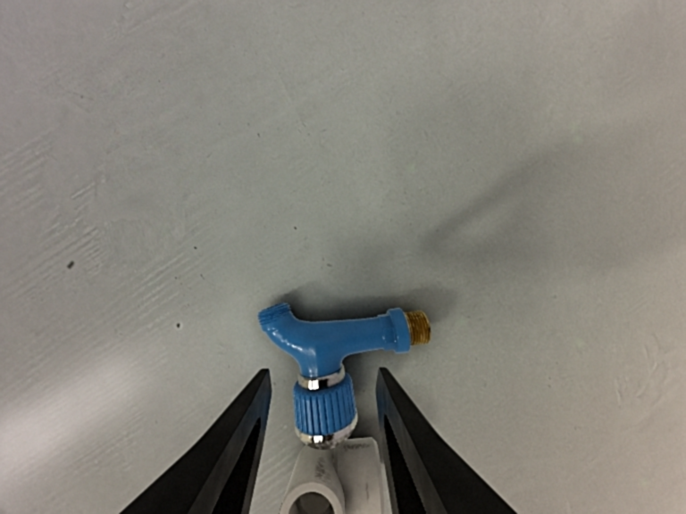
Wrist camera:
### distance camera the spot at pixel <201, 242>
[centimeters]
15.6 cm

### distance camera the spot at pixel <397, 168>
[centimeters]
15.9 cm

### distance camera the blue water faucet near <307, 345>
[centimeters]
13.4 cm

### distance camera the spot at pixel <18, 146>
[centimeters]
14.9 cm

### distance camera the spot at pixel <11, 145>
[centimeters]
14.9 cm

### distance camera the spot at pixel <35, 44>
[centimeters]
14.7 cm

